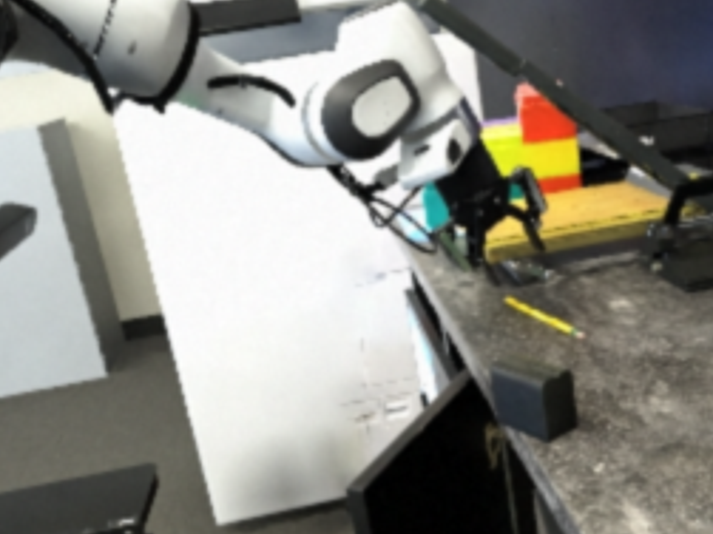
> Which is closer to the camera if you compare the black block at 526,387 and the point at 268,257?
the black block at 526,387
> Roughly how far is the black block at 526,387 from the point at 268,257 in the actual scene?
1.44 m
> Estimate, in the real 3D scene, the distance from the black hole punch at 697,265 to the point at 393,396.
1.27 m
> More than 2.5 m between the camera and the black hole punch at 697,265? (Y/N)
N
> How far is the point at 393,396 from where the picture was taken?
2.23 m
